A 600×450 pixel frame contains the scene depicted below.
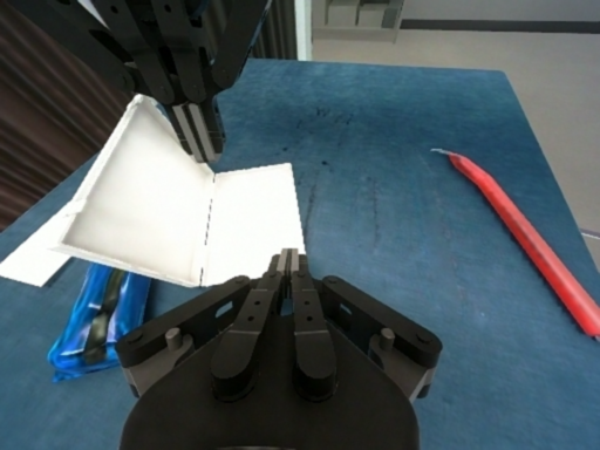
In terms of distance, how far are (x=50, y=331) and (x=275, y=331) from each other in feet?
0.750

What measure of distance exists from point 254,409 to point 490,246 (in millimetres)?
229

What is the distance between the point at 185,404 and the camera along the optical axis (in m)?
0.054

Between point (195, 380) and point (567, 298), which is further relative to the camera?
point (567, 298)

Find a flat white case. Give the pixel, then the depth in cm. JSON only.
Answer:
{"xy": [155, 205], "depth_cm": 15.3}

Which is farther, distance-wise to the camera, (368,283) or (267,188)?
(267,188)

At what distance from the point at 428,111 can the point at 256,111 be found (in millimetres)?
270

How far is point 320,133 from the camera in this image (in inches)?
11.00

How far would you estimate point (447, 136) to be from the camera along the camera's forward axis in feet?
0.845

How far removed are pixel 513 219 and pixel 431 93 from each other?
252 millimetres

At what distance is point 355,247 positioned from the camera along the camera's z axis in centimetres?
18.5

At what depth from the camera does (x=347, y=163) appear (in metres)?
0.244

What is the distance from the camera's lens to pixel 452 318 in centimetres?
15.0

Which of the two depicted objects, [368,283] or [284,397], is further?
[368,283]

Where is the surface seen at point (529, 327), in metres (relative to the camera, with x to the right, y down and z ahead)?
(0.173, 0.077, 0.144)

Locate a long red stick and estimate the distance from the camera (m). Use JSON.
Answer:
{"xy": [537, 250], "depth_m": 0.162}

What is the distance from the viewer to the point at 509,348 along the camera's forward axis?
5.44 inches

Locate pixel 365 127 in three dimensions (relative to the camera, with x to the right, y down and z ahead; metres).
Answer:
(0.095, -0.143, 0.280)

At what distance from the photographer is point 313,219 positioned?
0.672ft
